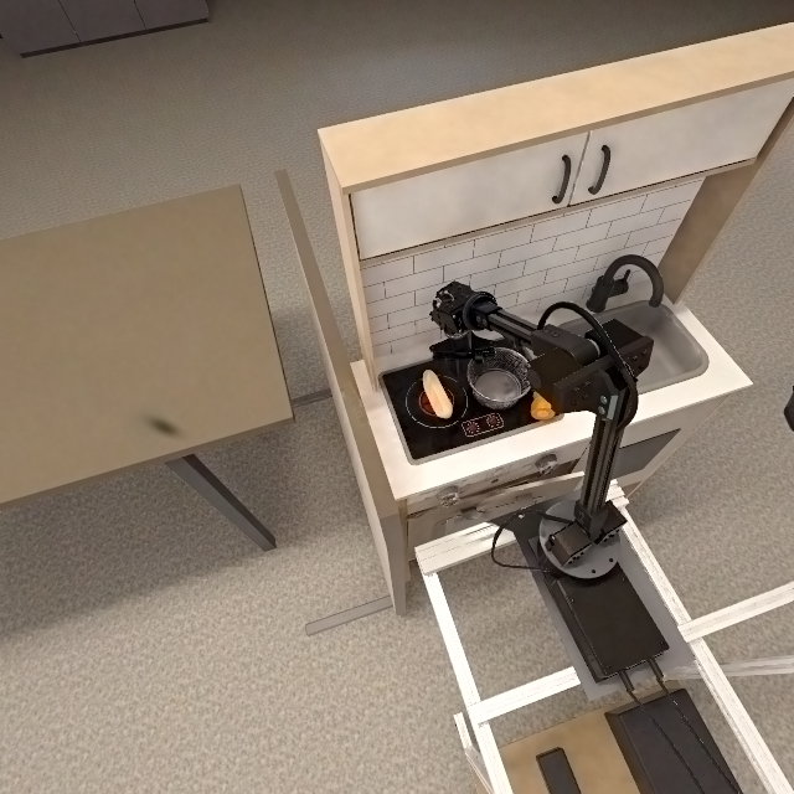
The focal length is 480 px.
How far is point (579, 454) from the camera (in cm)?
87.6
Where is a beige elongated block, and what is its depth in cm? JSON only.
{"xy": [434, 395], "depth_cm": 81.0}
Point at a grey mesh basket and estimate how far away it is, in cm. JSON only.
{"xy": [493, 385], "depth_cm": 84.6}
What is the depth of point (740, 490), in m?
1.416
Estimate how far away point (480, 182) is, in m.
0.576
